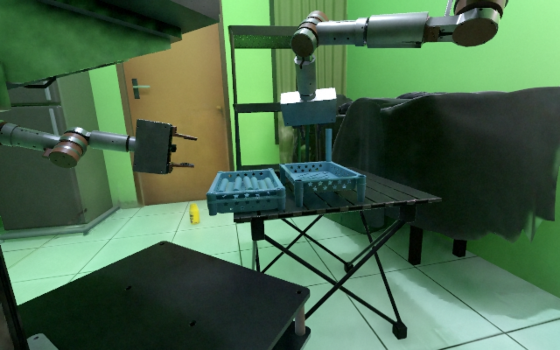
From the camera's point of view, is the tiered rack @ (278, 45) or the empty light blue tray @ (305, 182) farther away?
Farther: the tiered rack
Out of pixel (153, 46) and pixel (175, 156), which is closer in?
Pixel (153, 46) is in front.
How far is pixel (465, 300) from me, looking through this camera?
I'd estimate 98.3cm.
